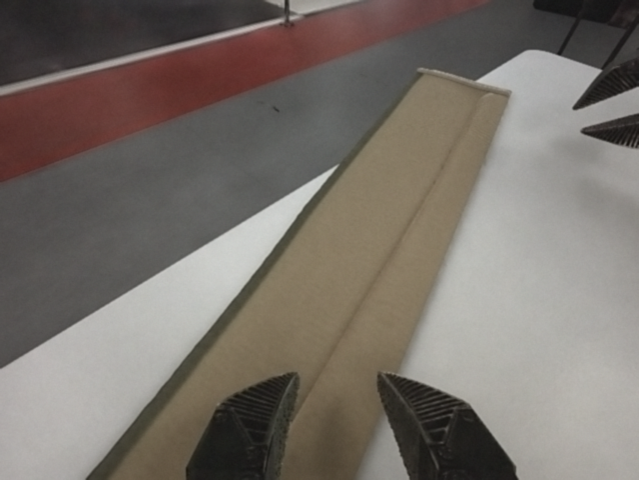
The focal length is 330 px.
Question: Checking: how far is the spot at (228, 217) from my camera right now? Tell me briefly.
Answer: Roughly 139.1 cm from the viewpoint.

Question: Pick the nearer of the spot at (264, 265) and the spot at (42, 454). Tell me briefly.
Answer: Going with the spot at (42, 454).

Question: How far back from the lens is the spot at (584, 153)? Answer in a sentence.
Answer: That's 41.5 cm.

